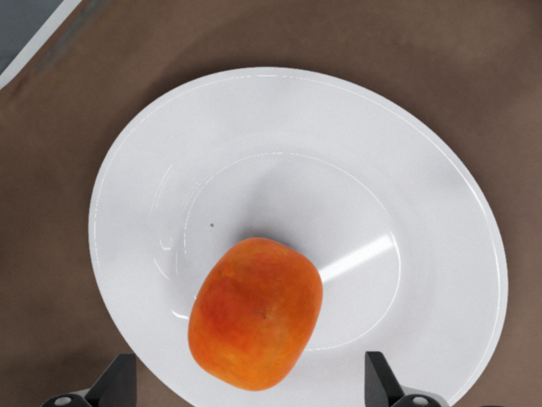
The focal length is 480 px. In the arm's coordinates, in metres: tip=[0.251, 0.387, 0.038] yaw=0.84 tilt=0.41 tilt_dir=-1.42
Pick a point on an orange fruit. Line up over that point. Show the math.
Orange fruit: at (229, 314)
Where the gripper would land: (269, 325)
Error right in the picture ≈ -0.018 m
Error up in the picture ≈ 0.004 m
Picture right, in the arm's axes = (cos(yaw), sin(yaw)) = (cos(0.84), sin(0.84)) = (0.667, 0.745)
Picture up, in the arm's axes = (-sin(yaw), cos(yaw)) = (-0.745, 0.667)
Move = error right × picture right + error up × picture up = -0.018 × (0.667, 0.745) + 0.004 × (-0.745, 0.667) = (-0.015, -0.011) m
New position = tip + move = (0.251, 0.387) + (-0.015, -0.011) = (0.236, 0.376) m
Distance to move = √((-0.015)² + (-0.011)²) = 0.019 m
Lined up to begin with (within 0.02 m)? 0.019 < 0.02, so yes
